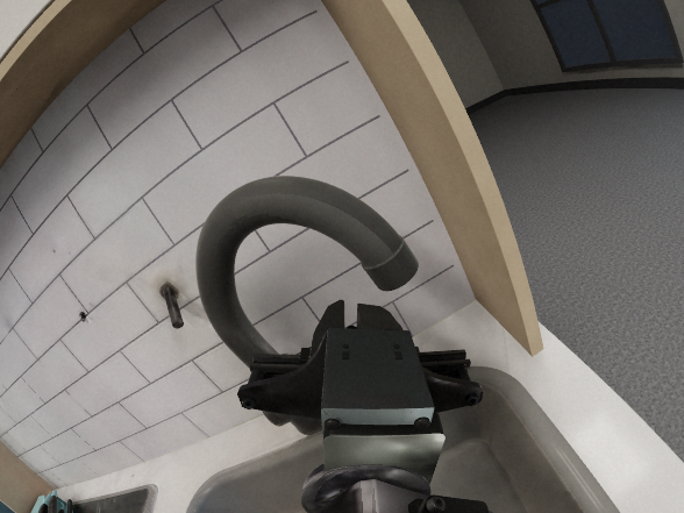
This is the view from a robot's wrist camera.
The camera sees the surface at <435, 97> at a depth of 117 mm.
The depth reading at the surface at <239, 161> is 186 mm.
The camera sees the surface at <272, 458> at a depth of 198 mm.
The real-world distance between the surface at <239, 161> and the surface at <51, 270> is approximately 170 mm.
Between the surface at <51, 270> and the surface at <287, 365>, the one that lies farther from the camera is the surface at <51, 270>.
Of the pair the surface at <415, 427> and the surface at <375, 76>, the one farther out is the surface at <375, 76>.
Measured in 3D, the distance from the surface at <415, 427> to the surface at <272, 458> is 168 mm.
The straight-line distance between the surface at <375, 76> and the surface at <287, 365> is 153 mm.
